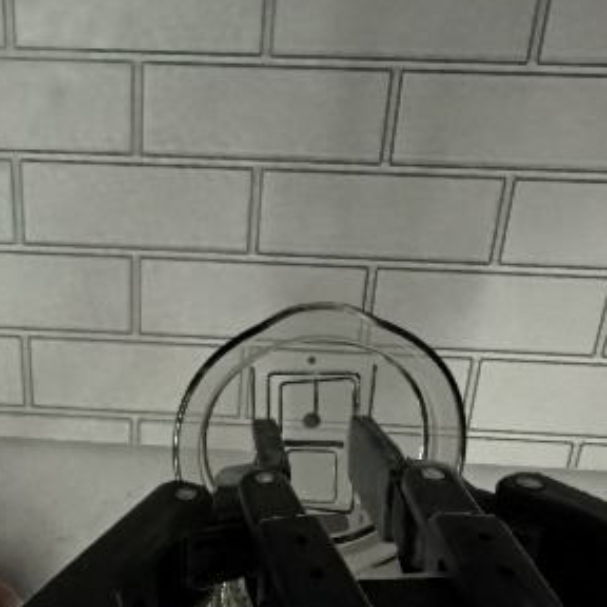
> Estimate how far the point at <102, 89> lies from the point at <319, 605> in the physical scene. Measure in cm. A rough figure will do. Don't use digits.
twenty centimetres
> Report the point-to-point distance between the point at <182, 323> and the point at <424, 256>. Measure in cm. A rough figure will do. Don't use digits.
ten centimetres
> distance from camera to the point at <182, 323>? Measure in cm. A rough figure will do. Don't use digits.
twenty-two centimetres
